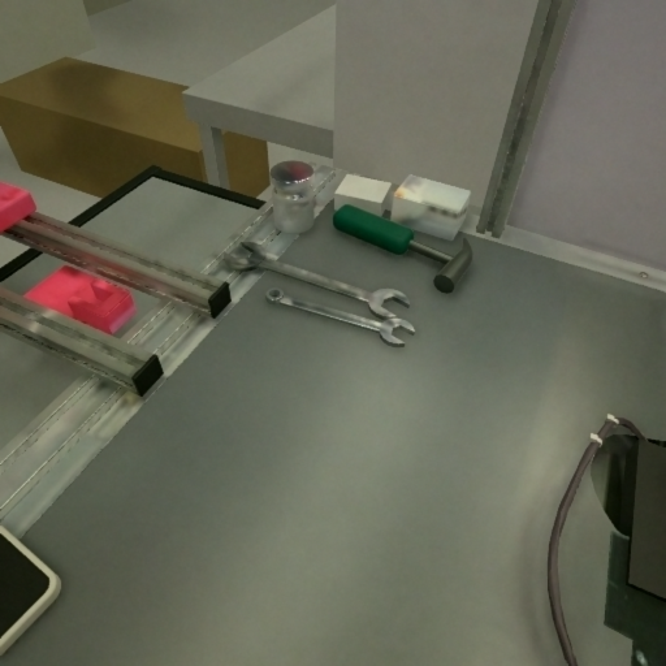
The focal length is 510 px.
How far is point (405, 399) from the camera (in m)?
0.449
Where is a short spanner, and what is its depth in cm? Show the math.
Pixel: (297, 303)
Edges: (266, 300), (392, 331)
Size in pixels = sqrt((392 - 266)^2 + (331 - 300)^2) = 130 px
Real size ≈ 13.1 cm
Distance = focal length * real size / size in pixels = 510 * 13.1 / 130 = 51.4 cm
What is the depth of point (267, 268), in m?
0.558
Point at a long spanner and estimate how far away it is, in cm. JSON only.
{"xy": [380, 298], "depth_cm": 52.7}
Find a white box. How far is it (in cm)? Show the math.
Pixel: (419, 213)
Edges: (392, 197), (465, 217)
Size in pixels = sqrt((465 - 392)^2 + (217 - 197)^2) = 76 px
Real size ≈ 9.0 cm
Distance = focal length * real size / size in pixels = 510 * 9.0 / 76 = 60.4 cm
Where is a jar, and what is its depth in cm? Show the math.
Pixel: (295, 207)
Edges: (292, 160), (292, 233)
Size in pixels = 233 - 160 = 73 px
Real size ≈ 8.2 cm
Distance = focal length * real size / size in pixels = 510 * 8.2 / 73 = 57.3 cm
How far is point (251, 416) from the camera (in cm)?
43.2
